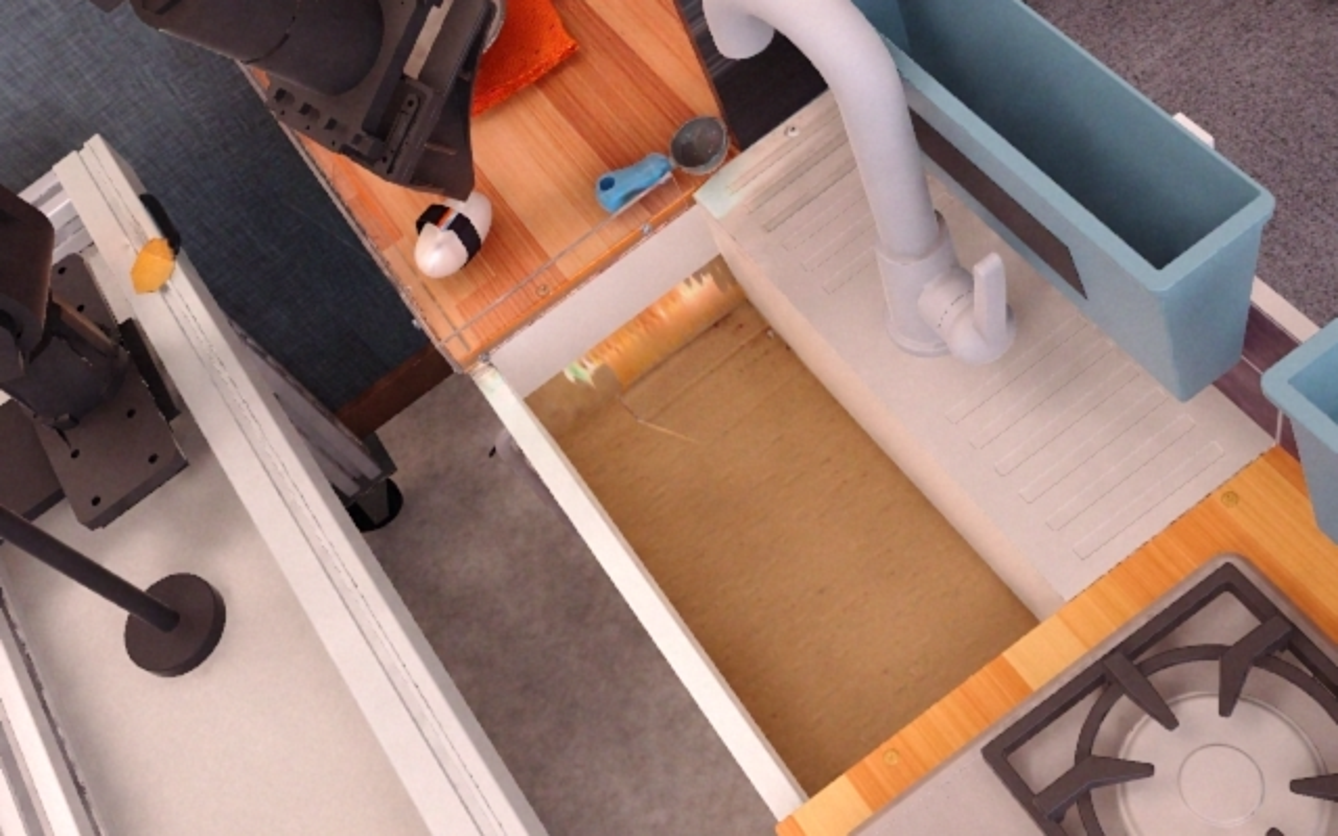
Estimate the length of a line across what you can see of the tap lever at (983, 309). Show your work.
True span ~ 2.9 cm
Edge pixels: (962, 296), (1015, 330)
Apparent span = sqrt((1015 - 962)**2 + (330 - 296)**2) = 63 px
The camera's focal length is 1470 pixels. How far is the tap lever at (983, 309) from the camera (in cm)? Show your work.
Depth = focal length * true span / apparent span = 1470 * 2.9 / 63 = 67.7 cm
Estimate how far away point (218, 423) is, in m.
0.860
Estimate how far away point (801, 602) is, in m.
0.796
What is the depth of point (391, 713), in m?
0.734
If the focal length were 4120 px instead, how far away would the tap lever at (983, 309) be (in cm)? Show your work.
Depth = focal length * true span / apparent span = 4120 * 2.9 / 63 = 189.7 cm
